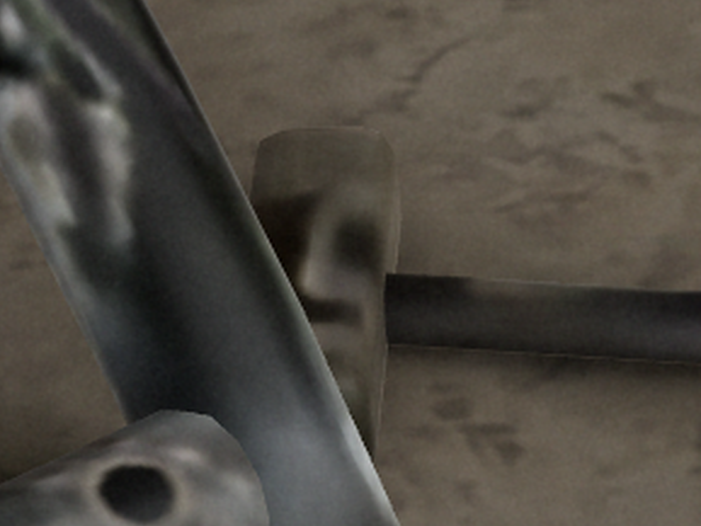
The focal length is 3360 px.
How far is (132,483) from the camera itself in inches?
13.50

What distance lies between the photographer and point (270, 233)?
0.93m

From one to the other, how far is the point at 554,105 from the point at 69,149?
676 mm

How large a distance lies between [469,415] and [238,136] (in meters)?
0.16

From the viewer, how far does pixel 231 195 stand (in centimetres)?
37.0

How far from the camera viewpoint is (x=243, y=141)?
1.03 meters

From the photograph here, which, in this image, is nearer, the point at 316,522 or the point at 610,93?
the point at 316,522

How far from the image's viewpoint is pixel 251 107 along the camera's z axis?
41.32 inches

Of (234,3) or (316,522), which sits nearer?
(316,522)

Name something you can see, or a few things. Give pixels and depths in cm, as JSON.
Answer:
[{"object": "bicycle", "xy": [234, 413], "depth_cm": 36.3}]

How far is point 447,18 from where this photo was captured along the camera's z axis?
3.543 feet

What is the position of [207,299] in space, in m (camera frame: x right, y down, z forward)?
(-0.016, 0.004, 0.365)

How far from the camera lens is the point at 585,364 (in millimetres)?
929

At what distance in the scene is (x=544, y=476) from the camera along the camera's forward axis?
0.89 m

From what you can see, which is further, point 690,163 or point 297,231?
point 690,163

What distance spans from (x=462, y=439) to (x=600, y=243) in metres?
0.09

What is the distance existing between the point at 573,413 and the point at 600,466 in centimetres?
2.4

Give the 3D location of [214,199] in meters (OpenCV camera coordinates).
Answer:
(-0.015, -0.007, 0.368)
